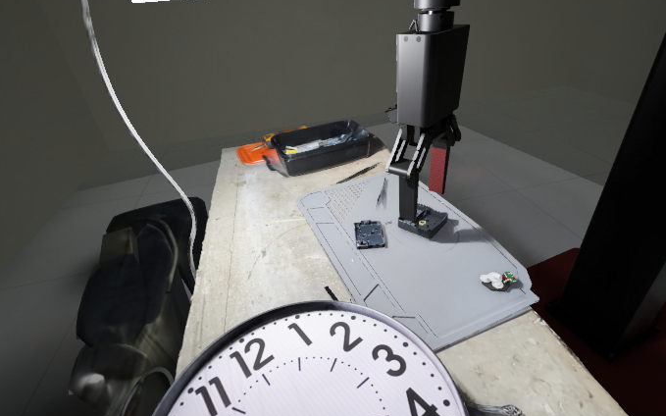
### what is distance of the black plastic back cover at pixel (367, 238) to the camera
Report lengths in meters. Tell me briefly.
Close to 0.49 metres.

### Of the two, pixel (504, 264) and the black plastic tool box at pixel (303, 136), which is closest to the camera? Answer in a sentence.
Pixel (504, 264) is nearer the lens.

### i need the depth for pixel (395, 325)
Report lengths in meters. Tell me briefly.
About 0.32 metres from the camera.

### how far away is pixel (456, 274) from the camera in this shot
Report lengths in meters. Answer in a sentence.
It's roughly 0.42 metres from the lens.

